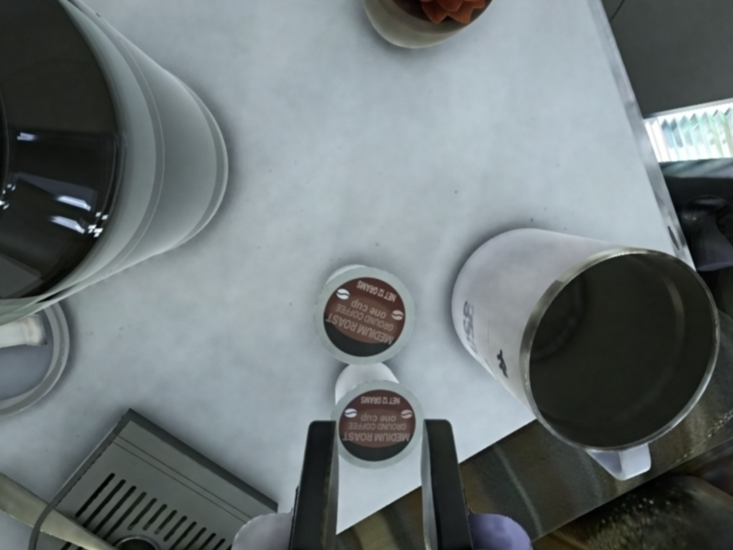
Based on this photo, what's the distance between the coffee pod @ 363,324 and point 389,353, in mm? 21 mm
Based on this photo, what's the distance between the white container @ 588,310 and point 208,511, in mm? 248 mm
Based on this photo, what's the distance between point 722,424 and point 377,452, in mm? 326 mm
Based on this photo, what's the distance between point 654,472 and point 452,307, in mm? 267 mm
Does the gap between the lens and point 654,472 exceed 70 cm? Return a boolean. false
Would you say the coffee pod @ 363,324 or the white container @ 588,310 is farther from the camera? the white container
